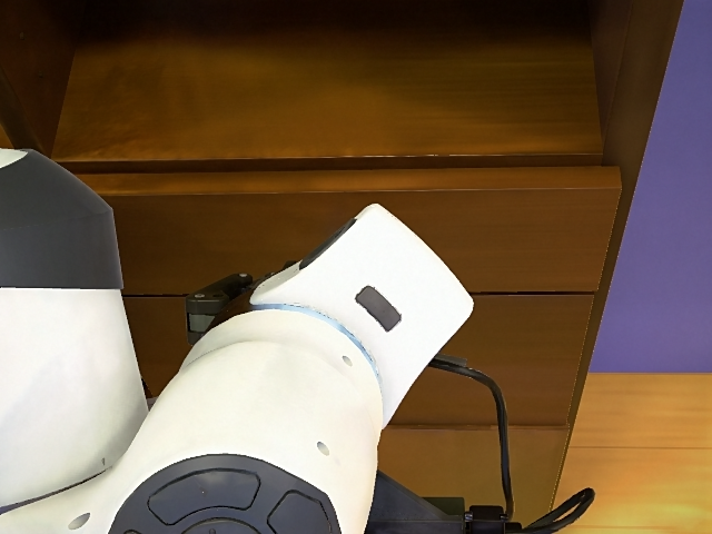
please estimate depth for the point at [629, 358]
[A] 941 mm
[B] 5402 mm
[C] 1684 mm
[D] 3017 mm
Answer:
[C] 1684 mm
Figure out whether the point at [82, 398] or the point at [243, 268] is nearer the camera.
[A] the point at [243, 268]
[B] the point at [82, 398]
Answer:
[B] the point at [82, 398]
Looking at this photo, is the point at [337, 337] farther from the camera than the point at [695, 157]?
[A] No
[B] Yes
Answer:
[A] No
900 mm — is the point at [581, 513] closer than that to the camera?
[A] Yes
[B] No
Answer:
[A] Yes
